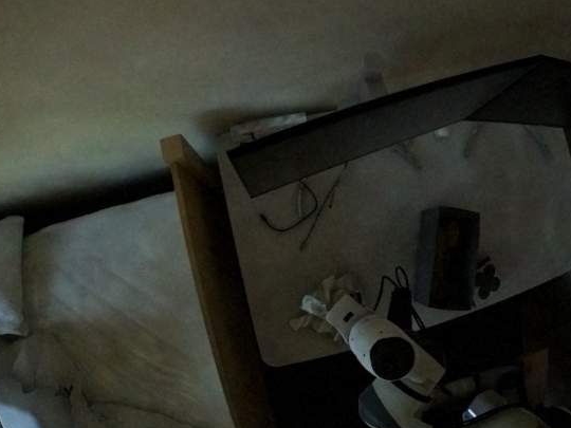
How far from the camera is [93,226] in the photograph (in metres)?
1.152

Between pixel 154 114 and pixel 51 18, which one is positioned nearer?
pixel 51 18

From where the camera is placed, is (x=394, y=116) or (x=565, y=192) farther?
(x=565, y=192)

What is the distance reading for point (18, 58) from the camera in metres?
0.389

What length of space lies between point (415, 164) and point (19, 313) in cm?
152.4

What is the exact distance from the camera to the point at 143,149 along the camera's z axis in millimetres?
1005

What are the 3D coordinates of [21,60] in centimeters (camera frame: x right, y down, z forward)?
(-41.3, -24.5, 39.8)

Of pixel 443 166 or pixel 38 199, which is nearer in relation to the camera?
pixel 443 166

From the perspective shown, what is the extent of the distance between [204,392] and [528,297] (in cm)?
188.4

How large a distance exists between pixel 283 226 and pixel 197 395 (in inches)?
27.59

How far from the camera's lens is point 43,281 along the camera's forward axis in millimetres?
1122

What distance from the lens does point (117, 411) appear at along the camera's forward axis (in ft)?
3.397

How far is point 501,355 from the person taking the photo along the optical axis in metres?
1.792

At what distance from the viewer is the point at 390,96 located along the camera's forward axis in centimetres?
47.1

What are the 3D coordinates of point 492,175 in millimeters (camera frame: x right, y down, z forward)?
(710, -132, 1043)

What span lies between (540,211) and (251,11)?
118.2 cm

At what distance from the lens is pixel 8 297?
0.991m
